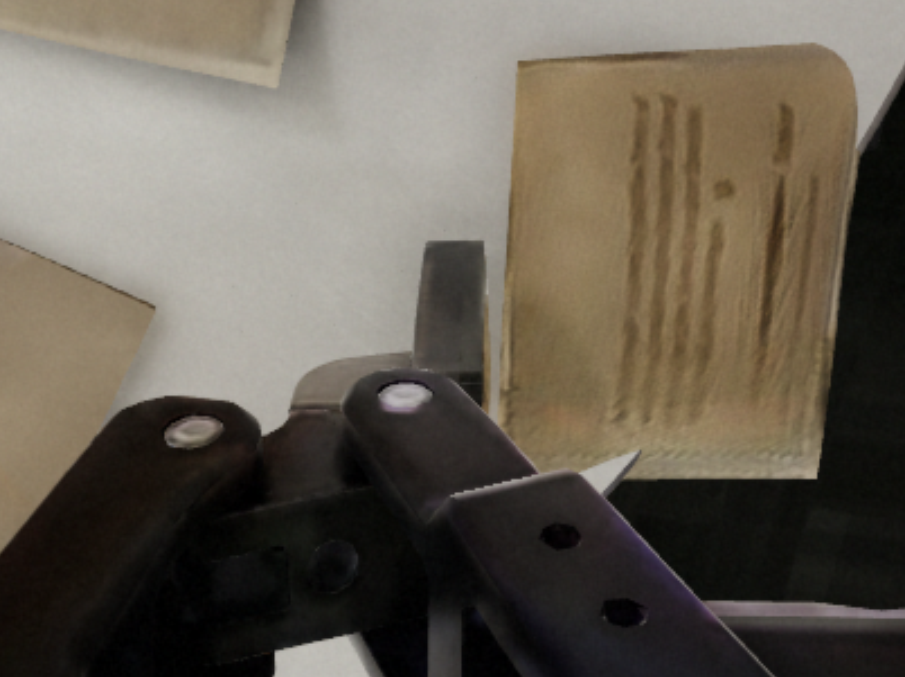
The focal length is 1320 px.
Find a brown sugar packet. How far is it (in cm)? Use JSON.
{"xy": [613, 158], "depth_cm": 17.5}
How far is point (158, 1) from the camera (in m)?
0.163
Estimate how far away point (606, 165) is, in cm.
17.5
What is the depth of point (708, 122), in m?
0.174
